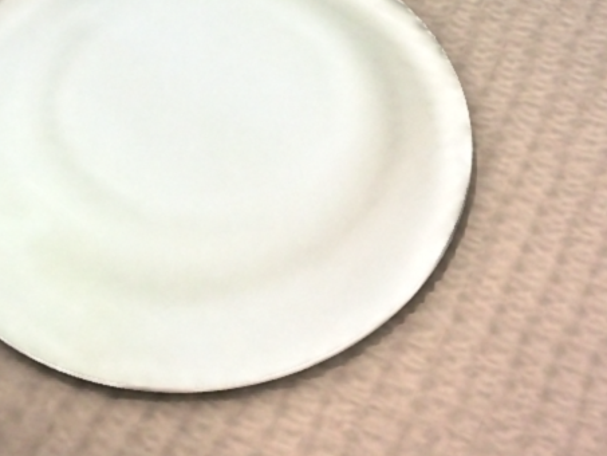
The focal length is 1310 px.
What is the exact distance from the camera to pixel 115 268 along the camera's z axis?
385 millimetres

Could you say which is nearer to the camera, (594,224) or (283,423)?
(283,423)

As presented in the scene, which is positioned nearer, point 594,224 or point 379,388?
point 379,388

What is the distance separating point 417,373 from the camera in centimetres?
37.4

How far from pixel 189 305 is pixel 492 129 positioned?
116mm

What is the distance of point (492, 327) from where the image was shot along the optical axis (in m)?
0.382

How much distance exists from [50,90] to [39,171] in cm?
3.1

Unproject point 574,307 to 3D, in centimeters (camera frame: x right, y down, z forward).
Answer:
(8.0, 2.4, 38.6)

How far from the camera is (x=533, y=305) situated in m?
0.386

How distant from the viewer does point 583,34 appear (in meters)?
0.442

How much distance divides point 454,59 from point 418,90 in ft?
0.080

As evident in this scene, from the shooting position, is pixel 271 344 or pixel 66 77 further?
pixel 66 77

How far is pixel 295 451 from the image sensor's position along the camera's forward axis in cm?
36.1

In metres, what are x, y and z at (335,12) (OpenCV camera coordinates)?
(0.011, -0.071, 0.436)

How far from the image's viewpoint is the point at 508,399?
0.370 metres

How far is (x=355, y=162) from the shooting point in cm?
40.6

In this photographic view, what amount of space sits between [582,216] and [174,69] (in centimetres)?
13.8
